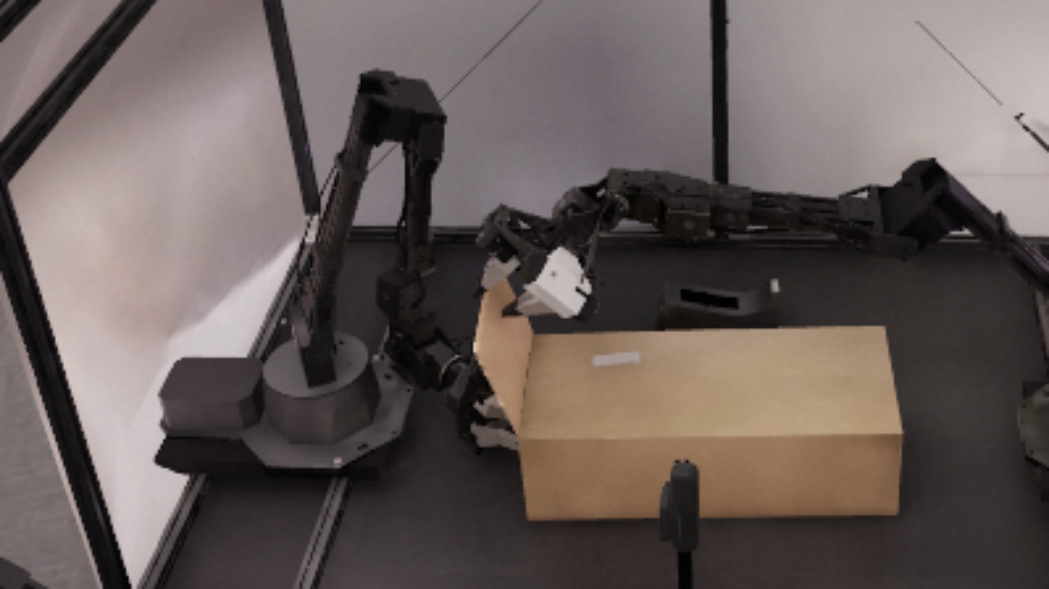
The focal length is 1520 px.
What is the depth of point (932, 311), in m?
2.005
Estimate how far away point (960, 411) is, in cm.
183.8
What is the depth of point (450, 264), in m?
2.148
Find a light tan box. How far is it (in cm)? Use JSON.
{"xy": [832, 427], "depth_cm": 164.0}
